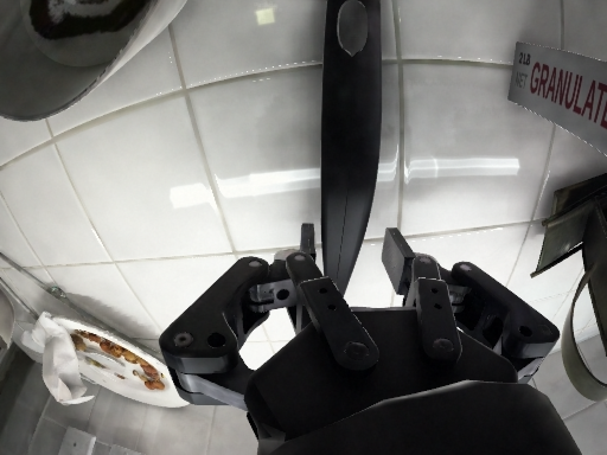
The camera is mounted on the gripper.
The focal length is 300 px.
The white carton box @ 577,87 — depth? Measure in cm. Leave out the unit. 7.8
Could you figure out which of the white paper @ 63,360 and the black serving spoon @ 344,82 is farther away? white paper
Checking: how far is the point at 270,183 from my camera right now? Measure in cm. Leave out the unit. 17.0
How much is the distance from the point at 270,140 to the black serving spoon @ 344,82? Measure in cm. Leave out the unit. 5.4
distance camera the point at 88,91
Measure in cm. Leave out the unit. 7.4
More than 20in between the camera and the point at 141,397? no
